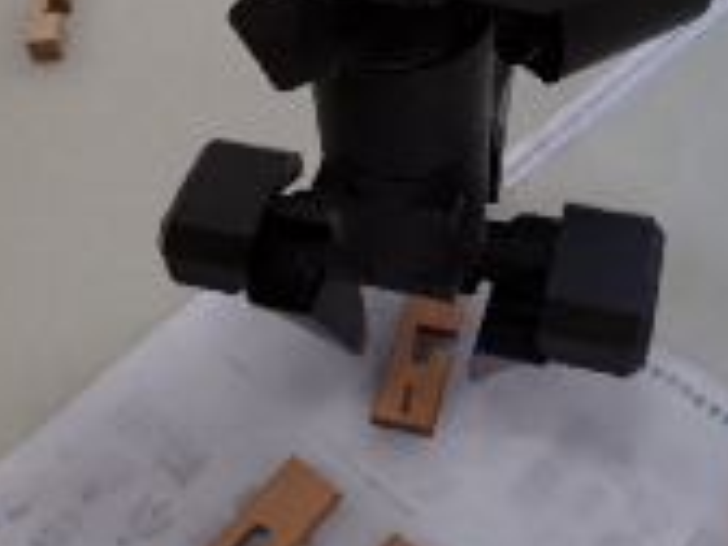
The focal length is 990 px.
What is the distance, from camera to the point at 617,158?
0.522 metres

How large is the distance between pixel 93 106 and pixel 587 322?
0.349 metres

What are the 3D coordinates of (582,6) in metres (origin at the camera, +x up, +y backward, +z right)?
(0.080, -0.286, 0.066)

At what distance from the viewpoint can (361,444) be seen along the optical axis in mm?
440

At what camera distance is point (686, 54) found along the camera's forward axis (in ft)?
1.846

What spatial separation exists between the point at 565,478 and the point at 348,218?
16.3 centimetres

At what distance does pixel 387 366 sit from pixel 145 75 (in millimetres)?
251

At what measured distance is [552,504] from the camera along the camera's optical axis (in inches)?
16.42

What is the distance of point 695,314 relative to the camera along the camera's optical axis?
46.4 cm

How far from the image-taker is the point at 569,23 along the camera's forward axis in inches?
11.30

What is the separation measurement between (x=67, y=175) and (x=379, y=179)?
0.953 ft

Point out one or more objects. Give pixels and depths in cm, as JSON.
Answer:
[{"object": "brown slotted wooden block", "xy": [405, 379], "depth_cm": 44.6}]

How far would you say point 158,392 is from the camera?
0.463m

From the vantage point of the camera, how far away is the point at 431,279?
0.347m

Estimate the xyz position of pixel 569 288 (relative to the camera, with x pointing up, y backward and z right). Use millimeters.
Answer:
(-5, -345, 73)
